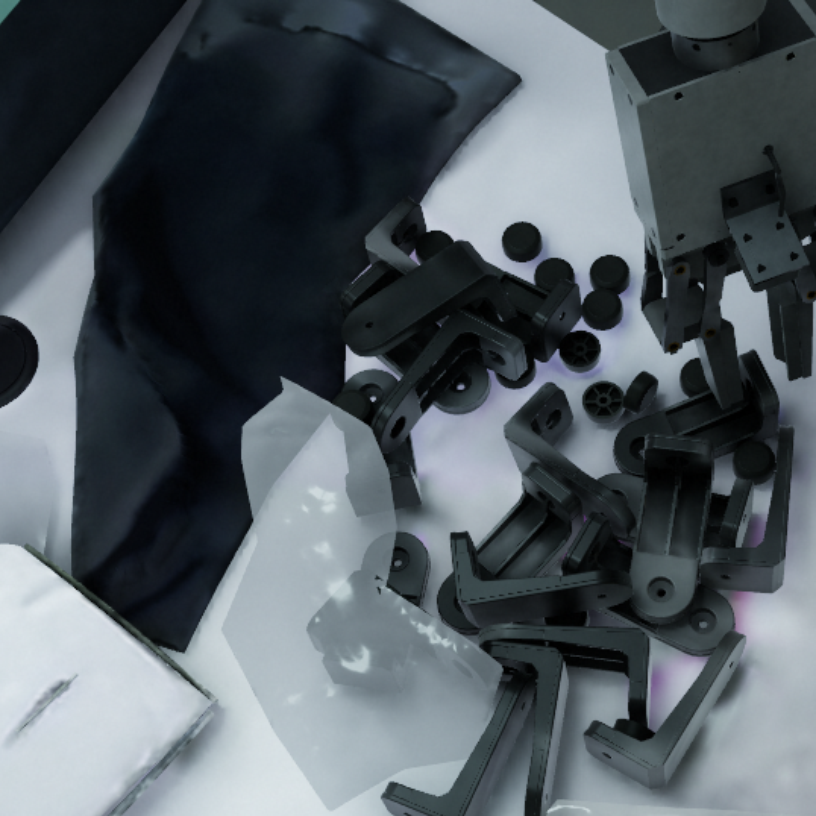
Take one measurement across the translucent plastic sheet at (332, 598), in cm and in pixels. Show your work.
Physical size ≈ 19.4 cm
Edge pixels: (242, 435), (424, 765)
Size in the image = sqrt((424 - 242)^2 + (765 - 435)^2) = 377 px
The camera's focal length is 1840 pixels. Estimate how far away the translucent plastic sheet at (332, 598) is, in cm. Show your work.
Distance = focal length * physical size / size in the image = 1840 * 19.4 / 377 = 94.7 cm
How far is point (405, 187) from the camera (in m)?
1.05
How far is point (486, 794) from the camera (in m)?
0.89
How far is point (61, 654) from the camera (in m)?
0.90
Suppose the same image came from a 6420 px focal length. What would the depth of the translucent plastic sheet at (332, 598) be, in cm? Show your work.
Distance = focal length * physical size / size in the image = 6420 * 19.4 / 377 = 330.4 cm
